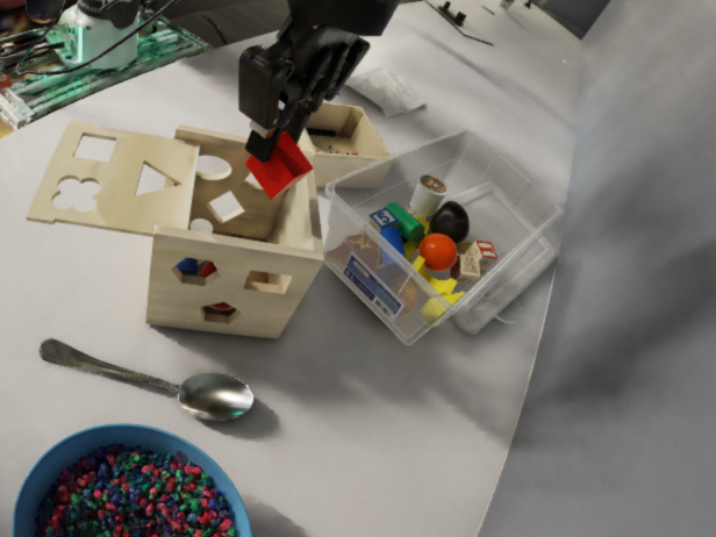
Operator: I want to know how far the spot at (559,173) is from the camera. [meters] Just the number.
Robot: 1.080
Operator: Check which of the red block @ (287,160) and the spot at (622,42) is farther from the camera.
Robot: spot at (622,42)
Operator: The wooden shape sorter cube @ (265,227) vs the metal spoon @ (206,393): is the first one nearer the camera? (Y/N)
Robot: N
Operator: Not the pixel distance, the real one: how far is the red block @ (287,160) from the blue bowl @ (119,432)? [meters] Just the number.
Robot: 0.249
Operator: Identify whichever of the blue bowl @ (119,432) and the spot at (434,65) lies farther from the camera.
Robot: spot at (434,65)
